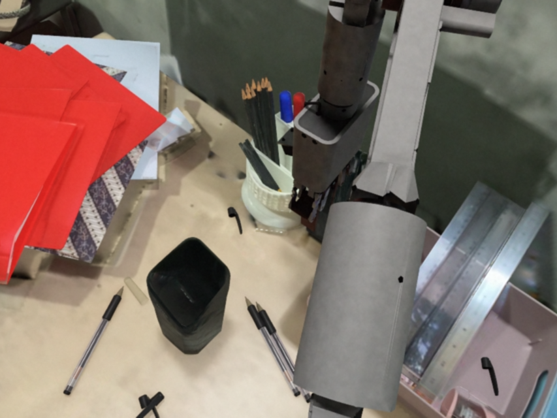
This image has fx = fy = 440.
1. The black holder at (188,309) from pixel (8,157), distance?
a) 0.174 metres
b) 0.342 metres
c) 0.089 metres
d) 0.045 metres
b
2. From where the camera stands, is pixel (407,18) or the black holder at (188,309) closer?
a) the black holder at (188,309)
b) pixel (407,18)
b
3. From where this photo was taken, how far away is the ruler at (460,250)?
a) 0.444 metres
b) 0.641 metres
b
4. When you look at this photo, can you tell me which of the two, pixel (35,5) or pixel (542,351), is positioned farther away from the camera that took it?
a) pixel (542,351)
b) pixel (35,5)
b
5. Report the depth value at pixel (8,157).
a) 0.611 metres
b) 1.300 metres
c) 2.763 metres
d) 5.875 metres
a
6. Quick one: depth of pixel (268,148)?
a) 0.669 metres
b) 0.372 metres
a
7. Figure out whether pixel (145,149) or pixel (67,4) is nearer the camera.
a) pixel (67,4)
b) pixel (145,149)
b
